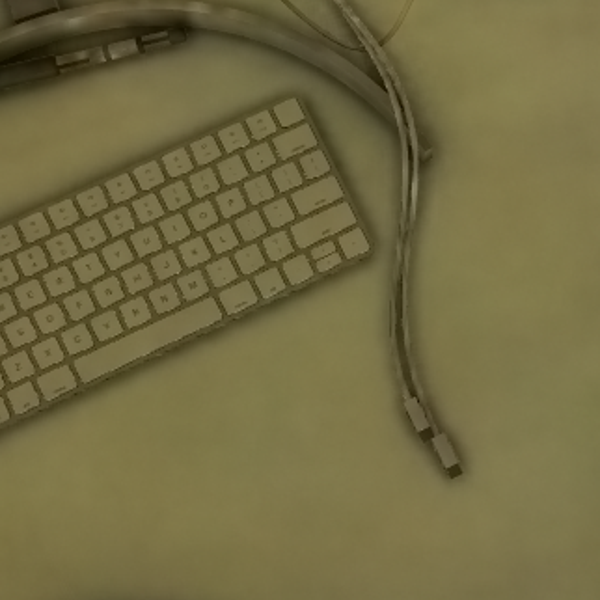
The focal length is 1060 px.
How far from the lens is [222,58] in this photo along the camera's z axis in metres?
0.703

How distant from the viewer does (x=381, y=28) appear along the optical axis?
69.8 cm

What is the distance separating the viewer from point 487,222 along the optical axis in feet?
2.167

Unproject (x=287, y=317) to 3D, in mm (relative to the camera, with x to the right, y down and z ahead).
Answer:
(-7, 11, 659)

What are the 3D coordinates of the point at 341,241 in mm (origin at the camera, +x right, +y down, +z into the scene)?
(27, -36, 661)

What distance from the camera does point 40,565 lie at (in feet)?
2.095

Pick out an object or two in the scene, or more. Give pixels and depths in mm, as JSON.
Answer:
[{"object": "white keyboard", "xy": [75, 289], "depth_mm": 669}, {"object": "white cable", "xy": [444, 450], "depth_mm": 623}]

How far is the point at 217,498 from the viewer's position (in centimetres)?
63.7

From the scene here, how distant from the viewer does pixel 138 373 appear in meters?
0.660

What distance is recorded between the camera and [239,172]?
0.674m

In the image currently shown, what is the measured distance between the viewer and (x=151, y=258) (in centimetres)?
66.8

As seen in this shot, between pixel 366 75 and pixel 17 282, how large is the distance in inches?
9.78
